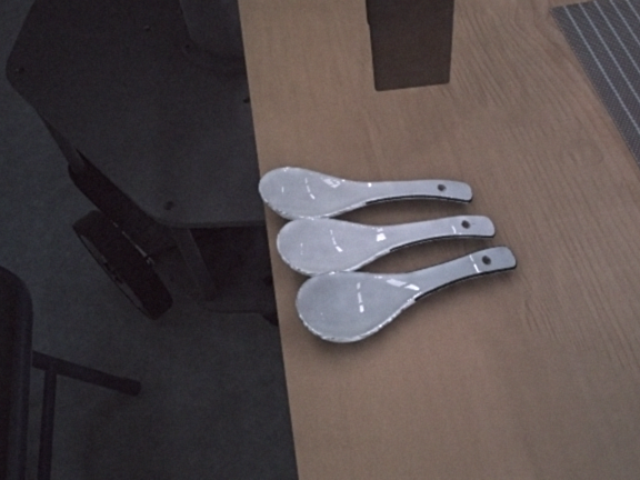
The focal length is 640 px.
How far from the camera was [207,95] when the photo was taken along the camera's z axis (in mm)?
836

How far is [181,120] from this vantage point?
813 mm

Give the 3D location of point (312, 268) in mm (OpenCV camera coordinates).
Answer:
(-4, 17, 384)

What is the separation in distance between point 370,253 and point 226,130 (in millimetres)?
464

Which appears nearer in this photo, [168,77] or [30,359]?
[30,359]

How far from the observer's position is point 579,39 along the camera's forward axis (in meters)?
0.48

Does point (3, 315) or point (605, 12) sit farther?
point (3, 315)

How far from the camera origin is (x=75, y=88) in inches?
33.99

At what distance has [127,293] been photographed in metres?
1.07

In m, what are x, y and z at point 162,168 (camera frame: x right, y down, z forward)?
(-0.188, -0.086, 0.770)

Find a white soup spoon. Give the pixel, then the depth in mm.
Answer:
[341,311], 368 mm

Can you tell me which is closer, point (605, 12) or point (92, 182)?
point (605, 12)

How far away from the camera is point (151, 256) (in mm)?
948

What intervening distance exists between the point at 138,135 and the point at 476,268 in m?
0.56

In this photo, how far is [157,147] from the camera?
0.79 m

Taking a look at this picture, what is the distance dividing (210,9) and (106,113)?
0.19 meters

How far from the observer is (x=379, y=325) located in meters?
0.35

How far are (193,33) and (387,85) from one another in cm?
69.3
